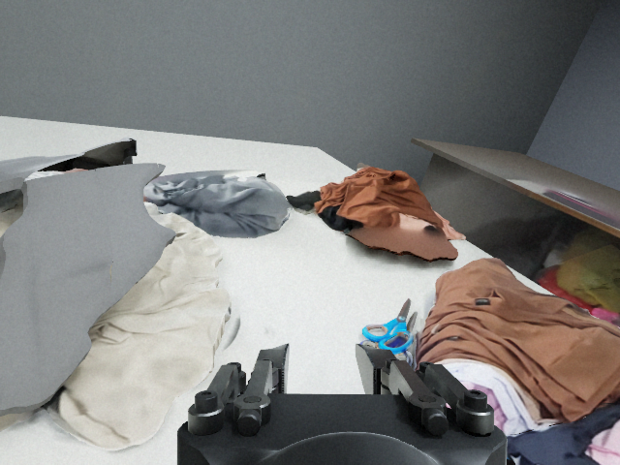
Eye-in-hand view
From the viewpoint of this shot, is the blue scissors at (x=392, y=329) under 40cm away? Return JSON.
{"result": false}
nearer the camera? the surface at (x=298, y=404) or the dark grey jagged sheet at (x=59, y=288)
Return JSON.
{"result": "surface at (x=298, y=404)"}
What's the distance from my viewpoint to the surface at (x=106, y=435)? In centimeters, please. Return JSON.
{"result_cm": 36.6}
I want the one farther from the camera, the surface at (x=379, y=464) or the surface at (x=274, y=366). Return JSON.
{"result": "surface at (x=274, y=366)"}
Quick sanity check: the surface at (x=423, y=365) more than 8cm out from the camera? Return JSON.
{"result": true}
